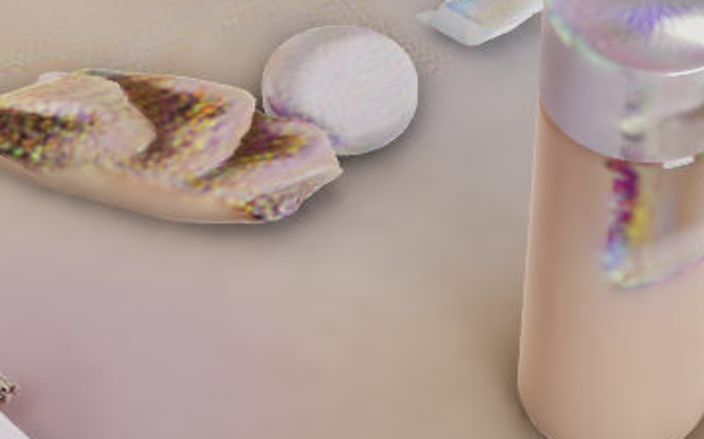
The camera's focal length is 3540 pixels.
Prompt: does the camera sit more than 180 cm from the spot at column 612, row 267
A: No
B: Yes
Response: A

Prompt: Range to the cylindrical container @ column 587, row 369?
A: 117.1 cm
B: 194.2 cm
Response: A

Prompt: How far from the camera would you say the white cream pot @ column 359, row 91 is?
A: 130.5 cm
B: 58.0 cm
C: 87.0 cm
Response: A

